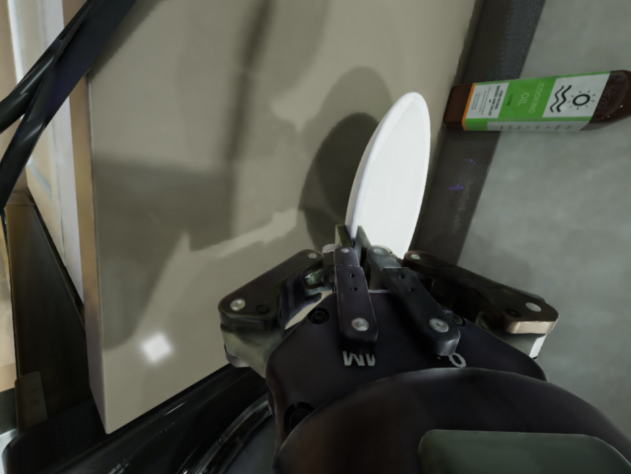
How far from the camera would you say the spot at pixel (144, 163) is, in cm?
I'd say 10.0 centimeters.
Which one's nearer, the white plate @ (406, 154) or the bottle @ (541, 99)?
I'd say the white plate.
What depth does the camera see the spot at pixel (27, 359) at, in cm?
16.7 centimeters from the camera.
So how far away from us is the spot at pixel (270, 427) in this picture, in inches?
Roughly 8.7 inches from the viewpoint.
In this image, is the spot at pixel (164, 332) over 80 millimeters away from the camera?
yes
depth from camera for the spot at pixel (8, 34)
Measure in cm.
Approximately 54.0 centimeters.
